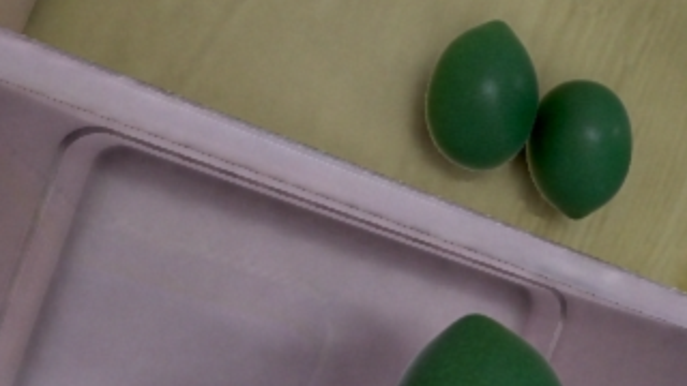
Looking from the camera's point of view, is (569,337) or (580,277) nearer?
(580,277)

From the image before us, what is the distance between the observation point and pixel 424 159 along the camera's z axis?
1.035 feet

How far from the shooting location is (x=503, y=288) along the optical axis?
319mm

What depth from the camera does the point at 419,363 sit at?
15.2cm

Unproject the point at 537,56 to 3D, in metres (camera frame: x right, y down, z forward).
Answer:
(0.110, -0.078, 0.316)

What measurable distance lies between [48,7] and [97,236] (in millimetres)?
104

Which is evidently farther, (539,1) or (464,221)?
(539,1)

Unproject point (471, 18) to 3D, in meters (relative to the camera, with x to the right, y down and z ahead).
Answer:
(0.071, -0.095, 0.313)

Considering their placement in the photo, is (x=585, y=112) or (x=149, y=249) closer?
(x=585, y=112)

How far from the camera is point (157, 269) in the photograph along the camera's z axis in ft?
1.007

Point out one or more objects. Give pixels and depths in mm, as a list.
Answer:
- green lime (578,183): 271 mm

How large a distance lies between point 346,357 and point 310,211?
8.3 cm

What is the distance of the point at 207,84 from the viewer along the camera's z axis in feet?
1.005

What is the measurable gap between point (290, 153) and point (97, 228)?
16.9 centimetres

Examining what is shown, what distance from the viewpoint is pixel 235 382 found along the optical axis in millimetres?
313

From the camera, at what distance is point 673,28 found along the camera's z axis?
321 mm

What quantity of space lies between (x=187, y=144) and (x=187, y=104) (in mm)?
11

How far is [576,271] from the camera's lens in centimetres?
17.8
